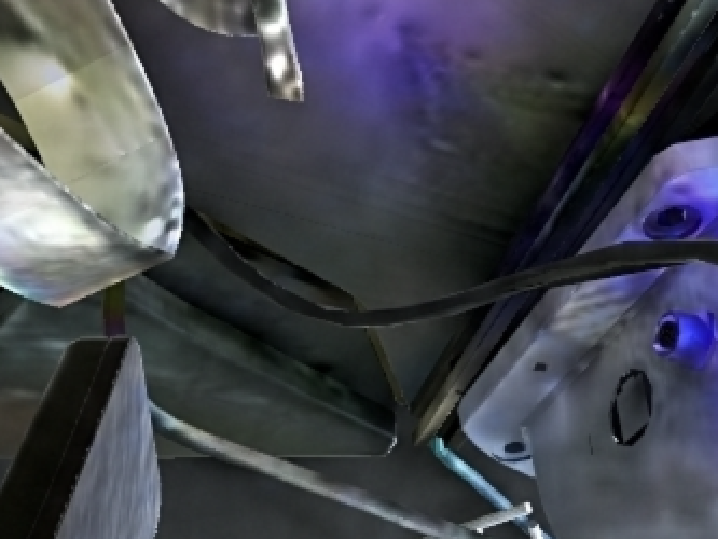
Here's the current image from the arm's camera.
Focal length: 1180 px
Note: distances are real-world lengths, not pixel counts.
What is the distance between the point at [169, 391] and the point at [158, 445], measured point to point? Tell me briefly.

~4.3 centimetres

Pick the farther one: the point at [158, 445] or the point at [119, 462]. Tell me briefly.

I think the point at [158, 445].

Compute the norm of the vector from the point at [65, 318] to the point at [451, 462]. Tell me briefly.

Approximately 18.8 centimetres.

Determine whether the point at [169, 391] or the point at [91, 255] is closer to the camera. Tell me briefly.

The point at [91, 255] is closer.

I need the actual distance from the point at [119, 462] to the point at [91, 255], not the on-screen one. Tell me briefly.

My estimate is 16.9 centimetres.

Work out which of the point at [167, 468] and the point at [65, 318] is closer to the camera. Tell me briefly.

The point at [65, 318] is the nearer one.

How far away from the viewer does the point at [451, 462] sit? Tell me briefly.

Roughly 52.4 centimetres.

